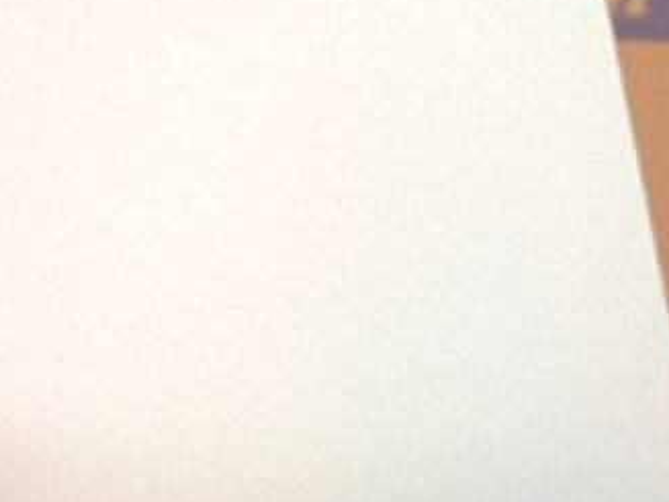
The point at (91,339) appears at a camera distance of 126 millimeters.
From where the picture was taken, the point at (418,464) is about 115 millimeters away.
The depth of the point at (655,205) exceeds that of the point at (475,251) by 89 millimeters.
